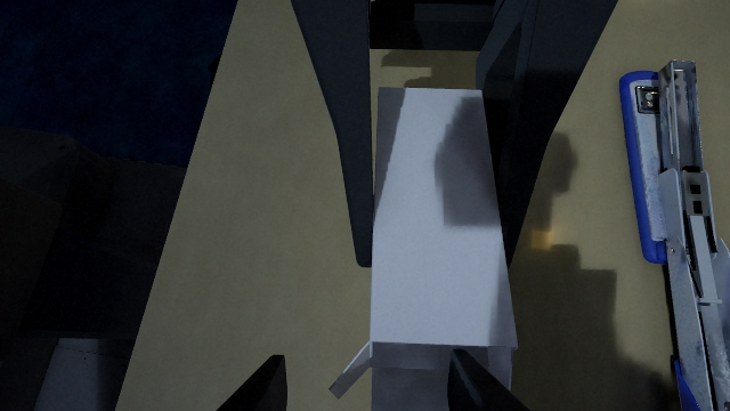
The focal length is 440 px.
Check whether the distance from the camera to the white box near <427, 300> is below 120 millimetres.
yes
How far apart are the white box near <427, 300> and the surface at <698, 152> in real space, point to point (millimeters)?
236 millimetres
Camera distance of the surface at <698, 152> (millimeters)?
248 millimetres
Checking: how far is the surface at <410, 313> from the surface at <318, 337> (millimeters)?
165 millimetres
